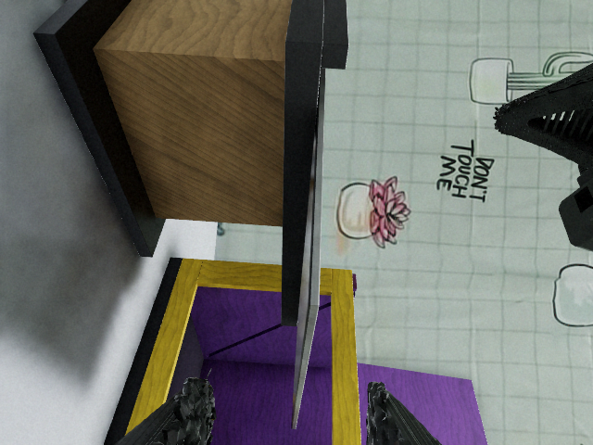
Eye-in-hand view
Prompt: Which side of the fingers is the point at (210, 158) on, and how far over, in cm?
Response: 4.6 cm to the left.

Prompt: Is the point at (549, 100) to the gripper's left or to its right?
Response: Right.

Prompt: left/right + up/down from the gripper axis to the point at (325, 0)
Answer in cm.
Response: 0.9 cm to the right and 9.5 cm up.

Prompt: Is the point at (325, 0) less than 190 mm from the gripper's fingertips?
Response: Yes.

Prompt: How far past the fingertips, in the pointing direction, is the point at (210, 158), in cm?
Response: 13.2 cm.

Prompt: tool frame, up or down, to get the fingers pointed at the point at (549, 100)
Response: Up.

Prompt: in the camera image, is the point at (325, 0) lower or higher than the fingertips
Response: Higher.

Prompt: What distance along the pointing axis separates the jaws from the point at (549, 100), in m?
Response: 0.156 m.

